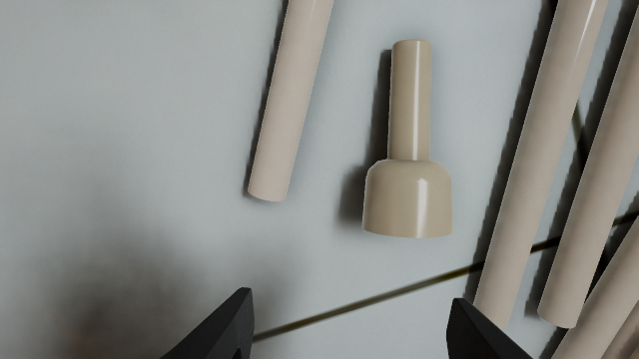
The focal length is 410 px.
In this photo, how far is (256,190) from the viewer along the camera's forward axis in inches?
7.60

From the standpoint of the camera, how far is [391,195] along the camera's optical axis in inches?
6.83

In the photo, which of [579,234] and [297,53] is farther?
[579,234]

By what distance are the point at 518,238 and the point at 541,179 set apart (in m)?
0.031

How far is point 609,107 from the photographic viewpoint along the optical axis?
193mm

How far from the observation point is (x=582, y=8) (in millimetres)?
173

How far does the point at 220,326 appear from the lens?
86 mm

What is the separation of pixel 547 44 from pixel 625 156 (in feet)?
0.207

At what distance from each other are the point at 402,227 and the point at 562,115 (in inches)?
3.53

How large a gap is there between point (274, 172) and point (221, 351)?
113 millimetres

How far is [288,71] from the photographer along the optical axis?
0.178m

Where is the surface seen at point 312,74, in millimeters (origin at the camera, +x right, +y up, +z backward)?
(-3, 46, -182)

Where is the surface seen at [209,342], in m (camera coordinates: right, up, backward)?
(-0.021, -0.031, -0.079)

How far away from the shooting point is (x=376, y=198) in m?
0.179

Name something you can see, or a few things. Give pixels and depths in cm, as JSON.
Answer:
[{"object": "beige tube", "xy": [578, 29], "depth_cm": 17.5}]

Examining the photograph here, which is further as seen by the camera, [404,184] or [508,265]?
[508,265]

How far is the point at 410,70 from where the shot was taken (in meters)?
0.178

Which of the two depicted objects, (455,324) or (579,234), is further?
(579,234)
